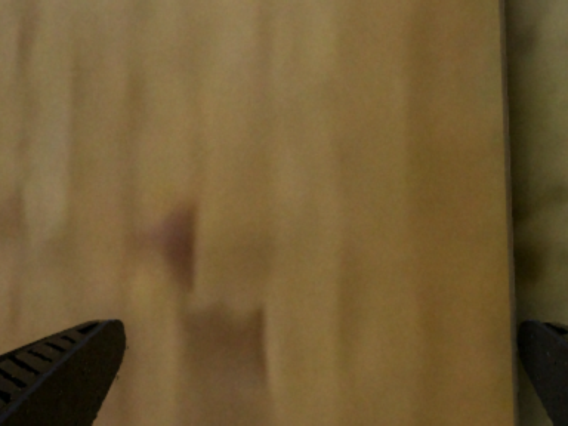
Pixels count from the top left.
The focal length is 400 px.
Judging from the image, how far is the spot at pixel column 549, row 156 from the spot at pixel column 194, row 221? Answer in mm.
100 mm
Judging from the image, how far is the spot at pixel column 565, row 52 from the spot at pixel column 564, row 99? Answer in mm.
13 mm
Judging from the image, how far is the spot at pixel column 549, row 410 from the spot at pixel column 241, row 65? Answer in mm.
113 mm
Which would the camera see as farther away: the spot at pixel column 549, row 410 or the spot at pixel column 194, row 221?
the spot at pixel column 194, row 221
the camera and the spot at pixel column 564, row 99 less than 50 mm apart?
no
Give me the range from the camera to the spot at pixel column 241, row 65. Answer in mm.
116 mm
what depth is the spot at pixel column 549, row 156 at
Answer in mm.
104 mm
